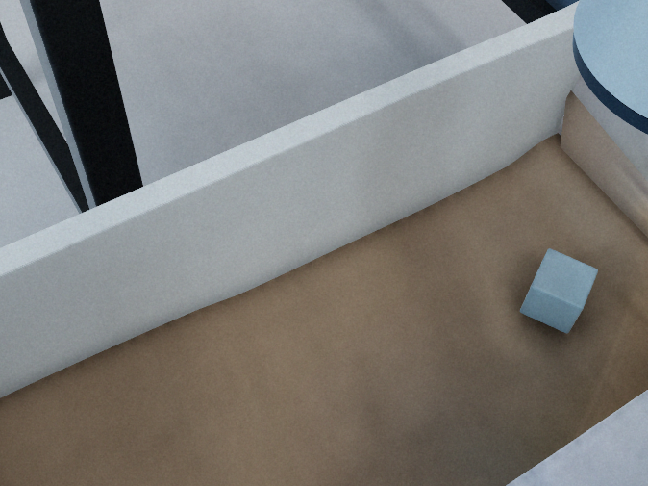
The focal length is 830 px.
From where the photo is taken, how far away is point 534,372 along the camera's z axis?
370 millimetres

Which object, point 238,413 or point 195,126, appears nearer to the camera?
point 238,413

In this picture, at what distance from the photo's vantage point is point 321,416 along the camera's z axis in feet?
1.15

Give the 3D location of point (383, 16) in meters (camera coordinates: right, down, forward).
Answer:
(0.082, -0.311, 1.134)

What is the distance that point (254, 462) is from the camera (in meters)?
0.33

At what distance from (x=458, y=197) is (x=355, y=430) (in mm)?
140

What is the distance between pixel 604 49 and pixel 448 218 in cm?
27.2

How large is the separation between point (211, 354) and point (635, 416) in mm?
180

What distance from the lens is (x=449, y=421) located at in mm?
353

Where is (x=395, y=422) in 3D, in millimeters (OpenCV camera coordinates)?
(31, 76, 351)

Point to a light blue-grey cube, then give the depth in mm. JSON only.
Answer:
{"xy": [574, 278], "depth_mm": 365}

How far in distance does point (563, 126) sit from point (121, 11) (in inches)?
33.03

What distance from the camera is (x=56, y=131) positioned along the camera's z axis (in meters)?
0.81

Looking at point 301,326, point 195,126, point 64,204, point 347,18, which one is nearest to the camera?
point 301,326

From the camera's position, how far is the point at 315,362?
364 mm

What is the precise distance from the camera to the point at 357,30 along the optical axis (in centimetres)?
111.7

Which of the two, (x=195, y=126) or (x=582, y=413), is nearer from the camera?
(x=582, y=413)

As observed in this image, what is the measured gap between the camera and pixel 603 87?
14.8cm
